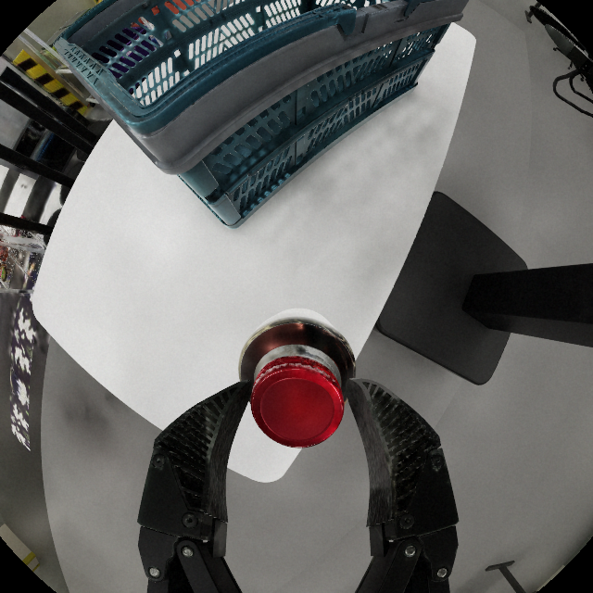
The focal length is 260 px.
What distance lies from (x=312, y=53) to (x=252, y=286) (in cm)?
28.4

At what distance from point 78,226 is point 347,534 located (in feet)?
6.344

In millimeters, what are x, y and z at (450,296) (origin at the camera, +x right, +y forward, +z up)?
(545, 819, 2)

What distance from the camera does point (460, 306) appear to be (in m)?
0.820

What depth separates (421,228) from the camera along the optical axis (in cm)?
81.5

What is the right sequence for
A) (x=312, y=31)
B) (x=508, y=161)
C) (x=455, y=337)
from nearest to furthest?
1. (x=312, y=31)
2. (x=455, y=337)
3. (x=508, y=161)

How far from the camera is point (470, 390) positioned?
113.6 centimetres

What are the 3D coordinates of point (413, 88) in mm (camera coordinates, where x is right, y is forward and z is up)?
(211, 335, 374)

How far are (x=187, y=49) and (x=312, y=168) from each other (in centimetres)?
30.1

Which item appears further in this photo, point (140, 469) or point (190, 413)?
point (140, 469)

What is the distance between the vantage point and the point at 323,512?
114.1 cm

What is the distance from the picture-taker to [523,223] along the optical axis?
1.128 metres

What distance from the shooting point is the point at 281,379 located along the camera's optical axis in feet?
0.310

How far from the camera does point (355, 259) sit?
0.355 metres

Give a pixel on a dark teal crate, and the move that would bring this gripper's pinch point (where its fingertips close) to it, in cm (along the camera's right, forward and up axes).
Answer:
(231, 158), offset (-9.8, 21.8, 24.2)

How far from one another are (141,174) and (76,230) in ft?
0.537

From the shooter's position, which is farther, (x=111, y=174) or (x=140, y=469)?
(x=140, y=469)

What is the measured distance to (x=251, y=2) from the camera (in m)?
0.234
